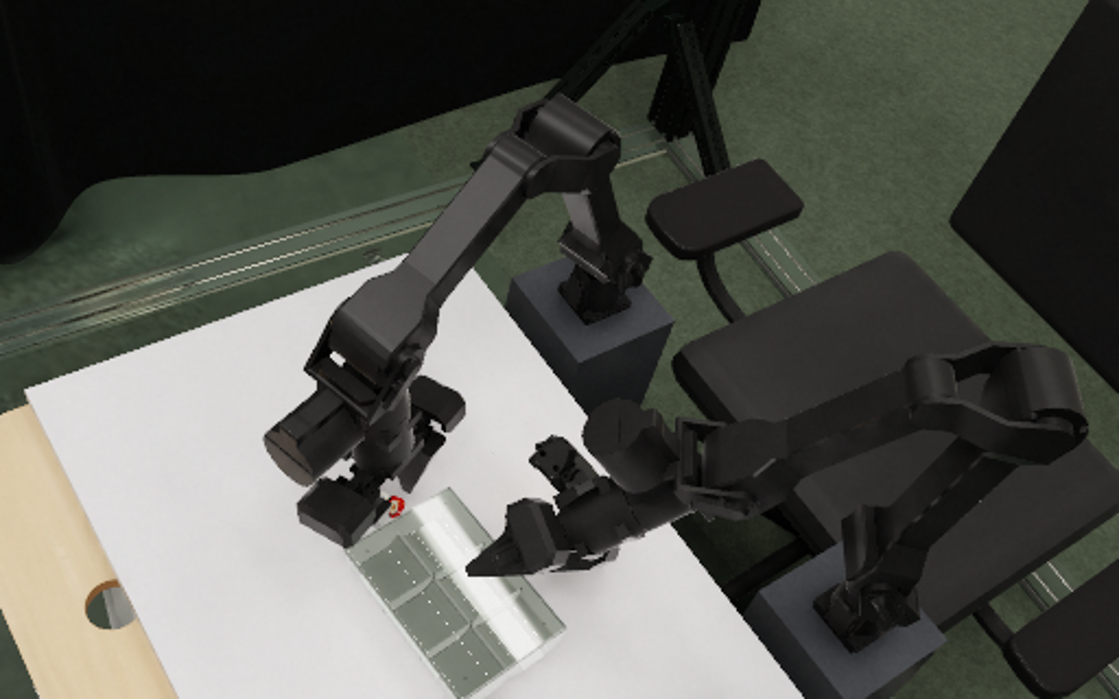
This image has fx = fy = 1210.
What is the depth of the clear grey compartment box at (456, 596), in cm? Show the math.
True size ≈ 18.2 cm
Endpoints: (397, 518), (516, 674)
Size in pixels = √((516 − 397)² + (674 − 518)²) = 196 px
Distance from the camera = focal length × true size / size in pixels = 1210 × 18.2 / 196 = 112.4 cm
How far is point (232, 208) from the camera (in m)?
2.204
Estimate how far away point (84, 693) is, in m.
1.046
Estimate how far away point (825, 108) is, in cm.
270.4
